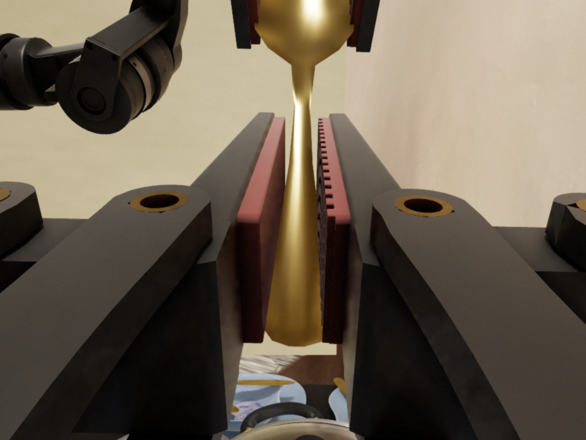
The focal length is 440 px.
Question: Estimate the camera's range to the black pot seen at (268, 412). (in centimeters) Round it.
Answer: ~58 cm

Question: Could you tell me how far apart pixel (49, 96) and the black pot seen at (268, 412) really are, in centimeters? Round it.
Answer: ~44 cm

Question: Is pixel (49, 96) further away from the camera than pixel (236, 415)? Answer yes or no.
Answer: no

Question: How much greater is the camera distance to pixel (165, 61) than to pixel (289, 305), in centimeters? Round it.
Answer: ~33 cm

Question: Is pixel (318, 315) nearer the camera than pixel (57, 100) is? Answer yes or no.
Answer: yes

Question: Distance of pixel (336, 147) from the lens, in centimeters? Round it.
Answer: ~9 cm

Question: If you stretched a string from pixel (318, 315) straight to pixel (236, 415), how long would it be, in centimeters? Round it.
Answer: ~68 cm

